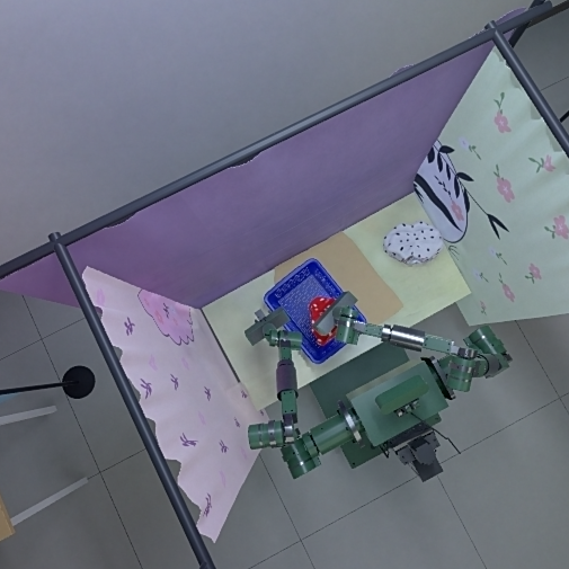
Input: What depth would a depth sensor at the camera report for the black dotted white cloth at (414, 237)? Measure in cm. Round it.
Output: 198 cm
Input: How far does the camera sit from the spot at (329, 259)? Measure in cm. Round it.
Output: 206 cm
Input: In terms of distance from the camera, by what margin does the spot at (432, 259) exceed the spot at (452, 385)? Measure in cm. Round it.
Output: 72 cm
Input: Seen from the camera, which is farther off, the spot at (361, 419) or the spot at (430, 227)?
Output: The spot at (430, 227)
